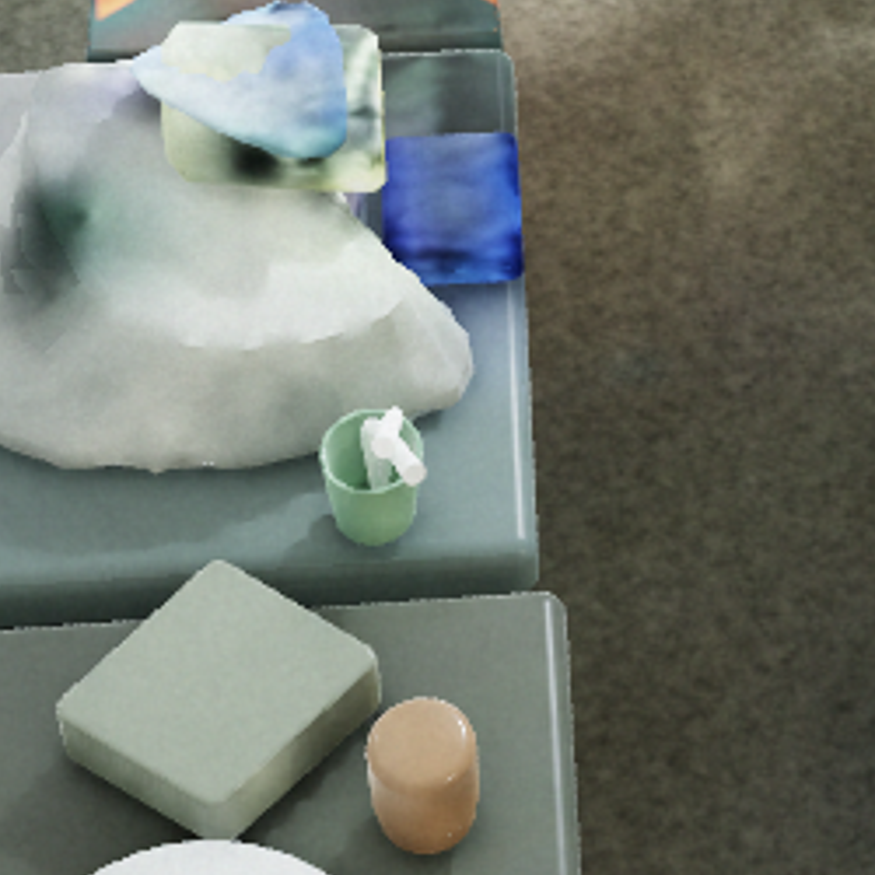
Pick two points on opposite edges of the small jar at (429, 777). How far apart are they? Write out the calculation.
Actual size ≈ 5.9 cm
Edges: (371, 777), (478, 777)
Size in pixels = 478 − 371 = 107 px
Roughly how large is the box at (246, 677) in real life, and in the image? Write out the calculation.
Actual size ≈ 14.1 cm
Edges: (123, 790), (314, 616)
Size in pixels = √((314 − 123)² + (790 − 616)²) = 258 px
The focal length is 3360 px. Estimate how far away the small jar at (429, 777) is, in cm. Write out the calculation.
Distance from the camera = focal length × actual size / size in pixels = 3360 × 5.9 / 107 = 185.3 cm
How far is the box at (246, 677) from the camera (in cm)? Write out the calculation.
Distance from the camera = focal length × actual size / size in pixels = 3360 × 14.1 / 258 = 183.6 cm
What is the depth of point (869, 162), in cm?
277.2
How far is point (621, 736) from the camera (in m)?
2.42
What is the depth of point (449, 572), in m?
2.00
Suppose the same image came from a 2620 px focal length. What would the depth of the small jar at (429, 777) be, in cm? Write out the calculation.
Distance from the camera = focal length × actual size / size in pixels = 2620 × 5.9 / 107 = 144.5 cm
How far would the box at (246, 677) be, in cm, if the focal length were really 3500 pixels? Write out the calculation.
Distance from the camera = focal length × actual size / size in pixels = 3500 × 14.1 / 258 = 191.3 cm
